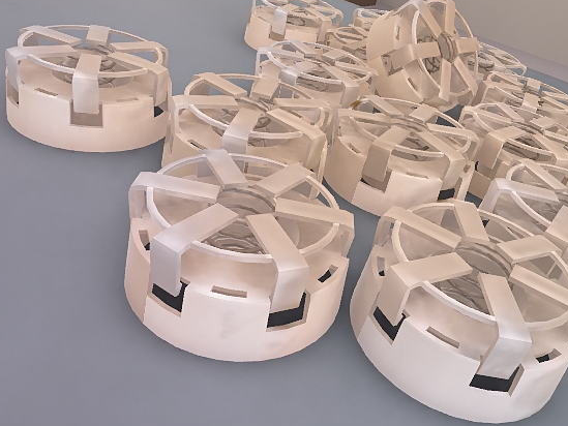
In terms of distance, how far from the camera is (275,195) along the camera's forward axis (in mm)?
156

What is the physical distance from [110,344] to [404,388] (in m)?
0.078

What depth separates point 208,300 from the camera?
130mm

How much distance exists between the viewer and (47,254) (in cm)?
16.1

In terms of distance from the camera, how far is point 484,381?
14.8cm

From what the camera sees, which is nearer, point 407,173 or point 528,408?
point 528,408

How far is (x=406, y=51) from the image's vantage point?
0.880 feet

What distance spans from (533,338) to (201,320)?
0.088 m

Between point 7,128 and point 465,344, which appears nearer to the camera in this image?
point 465,344

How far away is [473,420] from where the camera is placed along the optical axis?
0.443 ft

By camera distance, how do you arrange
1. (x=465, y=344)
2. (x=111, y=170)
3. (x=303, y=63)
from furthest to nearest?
(x=303, y=63), (x=111, y=170), (x=465, y=344)

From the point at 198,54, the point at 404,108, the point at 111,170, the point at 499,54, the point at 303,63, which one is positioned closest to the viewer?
the point at 111,170

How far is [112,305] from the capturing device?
0.489 feet

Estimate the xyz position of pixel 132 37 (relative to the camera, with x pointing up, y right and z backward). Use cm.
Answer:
(7.9, -6.8, -24.4)

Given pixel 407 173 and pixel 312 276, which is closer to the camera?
pixel 312 276

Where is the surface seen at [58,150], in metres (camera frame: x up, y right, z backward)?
(0.024, -0.087, -0.211)

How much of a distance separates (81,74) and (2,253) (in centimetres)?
7.5

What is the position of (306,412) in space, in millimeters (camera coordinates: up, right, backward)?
(-49, 6, -130)

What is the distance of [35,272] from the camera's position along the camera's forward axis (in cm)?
15.5

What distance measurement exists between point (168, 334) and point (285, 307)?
0.032m

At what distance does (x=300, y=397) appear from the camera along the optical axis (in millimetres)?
133

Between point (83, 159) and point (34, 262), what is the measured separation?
6.1cm

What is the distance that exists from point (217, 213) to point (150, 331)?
1.43 inches
